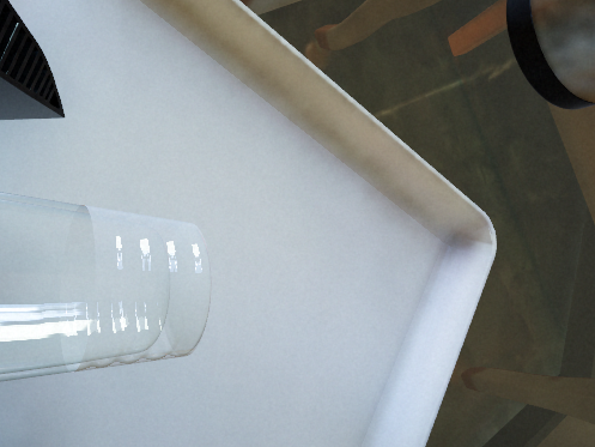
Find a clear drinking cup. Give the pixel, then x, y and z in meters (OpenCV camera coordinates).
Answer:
(147,293), at (-0.046, 0.021, 0.162)

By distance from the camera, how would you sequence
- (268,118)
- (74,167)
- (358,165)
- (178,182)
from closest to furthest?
(74,167) < (178,182) < (268,118) < (358,165)

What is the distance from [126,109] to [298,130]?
0.081 metres

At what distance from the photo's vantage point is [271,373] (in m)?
0.238

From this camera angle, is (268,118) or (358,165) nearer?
(268,118)

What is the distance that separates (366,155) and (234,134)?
2.75 inches

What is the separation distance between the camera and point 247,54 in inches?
9.36

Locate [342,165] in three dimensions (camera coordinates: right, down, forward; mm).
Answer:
(23, -29, 267)

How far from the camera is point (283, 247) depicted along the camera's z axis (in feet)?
0.808

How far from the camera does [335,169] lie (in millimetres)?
264

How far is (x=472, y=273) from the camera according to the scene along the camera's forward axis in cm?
28.5

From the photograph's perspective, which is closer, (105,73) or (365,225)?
(105,73)

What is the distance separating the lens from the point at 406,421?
0.260 metres

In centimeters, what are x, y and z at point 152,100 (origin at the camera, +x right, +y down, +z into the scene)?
(-6.1, -5.2, 22.1)

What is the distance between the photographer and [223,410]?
226 millimetres

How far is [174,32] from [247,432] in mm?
176

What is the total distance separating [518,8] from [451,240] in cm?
15.5

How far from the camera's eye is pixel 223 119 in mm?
237
